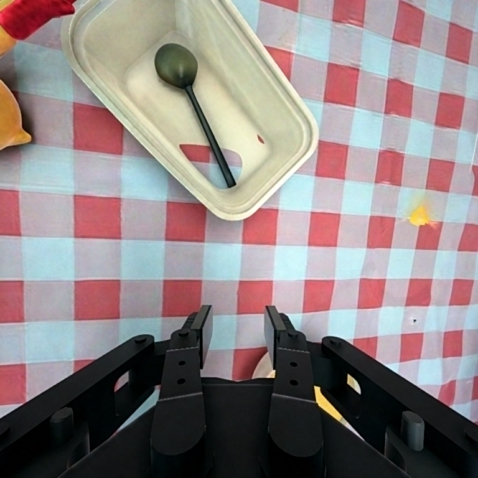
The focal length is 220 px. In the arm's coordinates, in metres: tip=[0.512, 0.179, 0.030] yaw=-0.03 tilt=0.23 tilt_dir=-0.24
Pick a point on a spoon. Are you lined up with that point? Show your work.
Spoon: pixel (177, 60)
Spot straight below the gripper: (219, 280)
Offset right in the image ≈ -0.038 m
Offset up in the image ≈ 0.201 m
Image right, in the arm's axes = (cos(yaw), sin(yaw)) = (cos(-0.03), sin(-0.03)) = (1.000, -0.030)
Image up, in the arm's axes = (-sin(yaw), cos(yaw)) = (0.030, 1.000)
Move = offset right * image right + offset up * image up = -0.038 * (1.000, -0.030) + 0.201 * (0.030, 1.000) = (-0.032, 0.202) m
Goal = tip + move = (0.512, 0.179) + (-0.032, 0.202) = (0.480, 0.381) m
Length of the move = sqrt((-0.032)^2 + 0.202^2) = 0.205 m
Lined up (within 0.02 m)? 0.205 >= 0.02, so no
